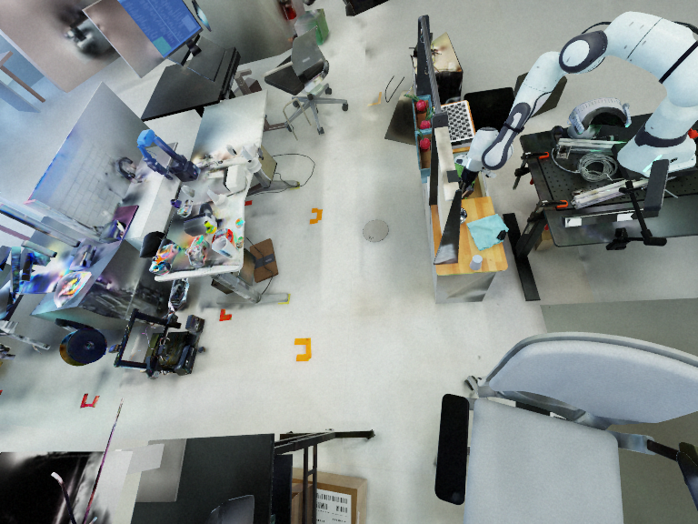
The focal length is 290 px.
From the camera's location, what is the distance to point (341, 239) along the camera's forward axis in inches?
86.89

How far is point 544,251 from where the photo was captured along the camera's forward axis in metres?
1.805

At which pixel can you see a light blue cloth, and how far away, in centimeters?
(485,228), 134.1 centimeters

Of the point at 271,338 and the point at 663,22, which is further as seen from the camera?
the point at 271,338

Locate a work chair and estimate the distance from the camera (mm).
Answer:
[296,79], 2512 mm

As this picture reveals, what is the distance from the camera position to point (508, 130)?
114.5cm

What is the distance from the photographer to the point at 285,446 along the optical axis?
1.038m

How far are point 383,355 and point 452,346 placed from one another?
402 millimetres

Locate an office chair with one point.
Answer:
(508, 477)

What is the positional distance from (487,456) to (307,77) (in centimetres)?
282.5

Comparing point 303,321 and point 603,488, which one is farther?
point 303,321

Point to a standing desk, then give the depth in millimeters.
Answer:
(244,468), 807 millimeters

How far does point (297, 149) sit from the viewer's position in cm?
277.6

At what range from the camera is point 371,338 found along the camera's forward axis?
1827 millimetres

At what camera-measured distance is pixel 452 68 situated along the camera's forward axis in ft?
6.639

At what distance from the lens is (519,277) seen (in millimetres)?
1747

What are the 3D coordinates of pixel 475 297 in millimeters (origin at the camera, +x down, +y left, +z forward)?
(204, -737, 1696)

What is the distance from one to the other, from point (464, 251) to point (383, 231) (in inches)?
34.56

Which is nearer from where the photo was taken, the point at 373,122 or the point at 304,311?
the point at 304,311

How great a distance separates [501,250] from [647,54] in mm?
738

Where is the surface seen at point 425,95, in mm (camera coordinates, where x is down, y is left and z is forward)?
(-954, -440, 1669)
